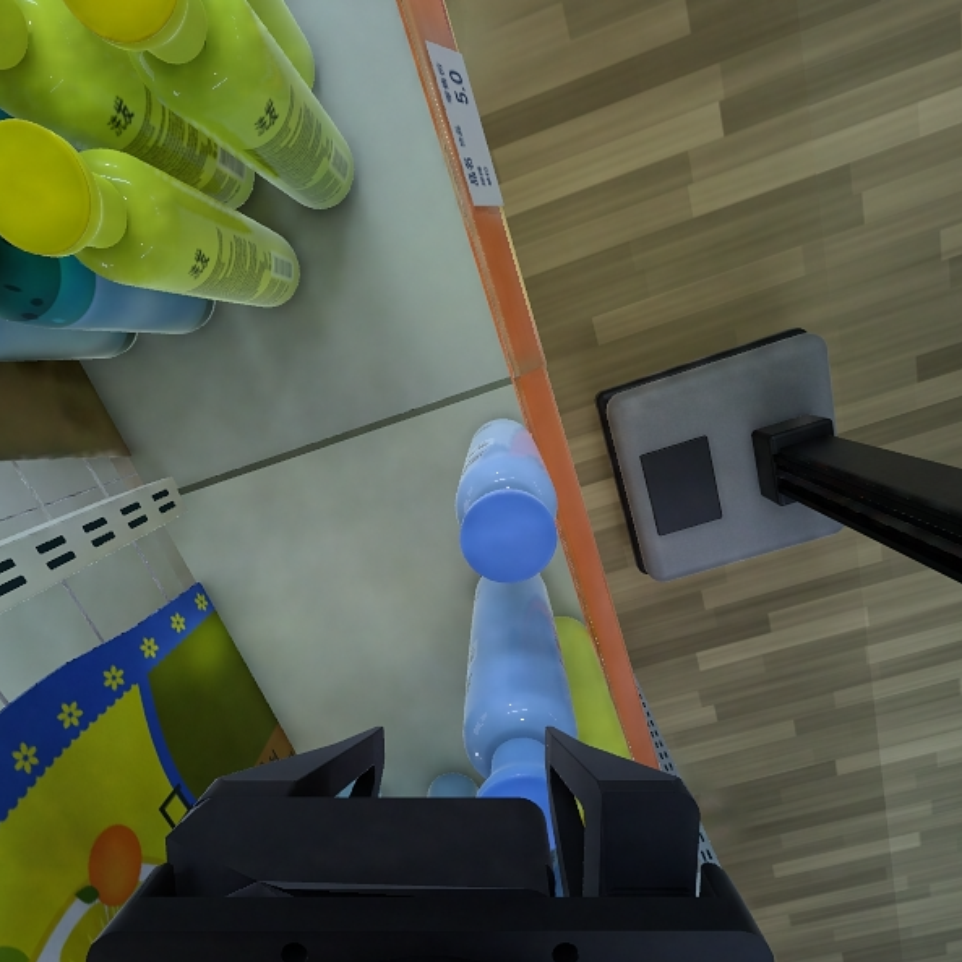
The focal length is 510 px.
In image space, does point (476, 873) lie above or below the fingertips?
below
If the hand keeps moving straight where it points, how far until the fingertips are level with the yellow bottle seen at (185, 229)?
approx. 66 mm
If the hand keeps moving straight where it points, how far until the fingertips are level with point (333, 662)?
approx. 262 mm
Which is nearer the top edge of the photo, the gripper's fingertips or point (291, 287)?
point (291, 287)
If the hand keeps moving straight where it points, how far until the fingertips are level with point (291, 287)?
approx. 193 mm
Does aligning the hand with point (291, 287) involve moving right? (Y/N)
N
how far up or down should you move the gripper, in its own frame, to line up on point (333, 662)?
83 mm down
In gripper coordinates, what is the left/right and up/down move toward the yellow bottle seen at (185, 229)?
122 mm to the left, then 196 mm up
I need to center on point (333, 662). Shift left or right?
left
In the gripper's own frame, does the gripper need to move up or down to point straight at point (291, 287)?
up
